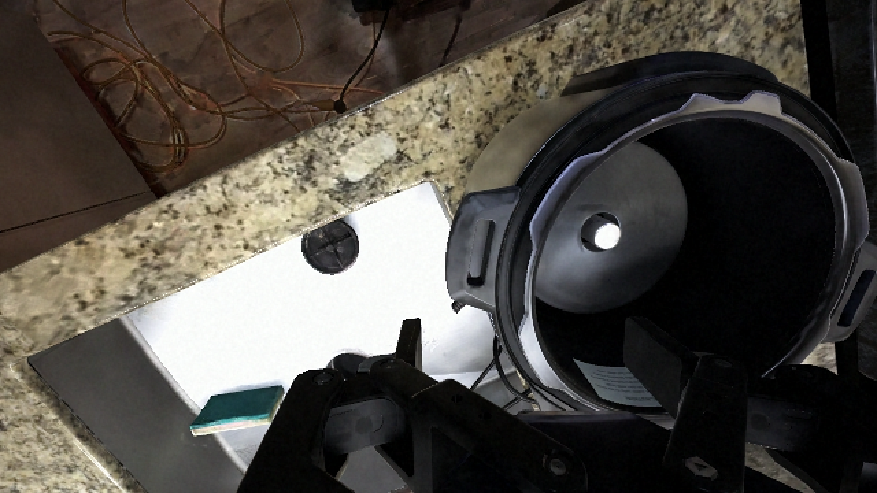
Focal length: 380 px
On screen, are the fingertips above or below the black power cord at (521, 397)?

above

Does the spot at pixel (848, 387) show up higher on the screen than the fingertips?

no

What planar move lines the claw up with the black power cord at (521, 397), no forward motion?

right: 6.7 cm and down: 20.9 cm

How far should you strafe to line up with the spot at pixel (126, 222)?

left: 35.1 cm

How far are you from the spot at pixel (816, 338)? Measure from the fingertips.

around 22.4 cm

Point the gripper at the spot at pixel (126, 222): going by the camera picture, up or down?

up

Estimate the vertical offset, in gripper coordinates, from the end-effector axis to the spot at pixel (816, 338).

down: 3.9 cm

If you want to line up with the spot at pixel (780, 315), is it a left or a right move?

right

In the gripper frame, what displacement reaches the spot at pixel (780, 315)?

right: 20.2 cm, down: 3.1 cm and forward: 8.9 cm

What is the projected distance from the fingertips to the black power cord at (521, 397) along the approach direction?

around 26.3 cm

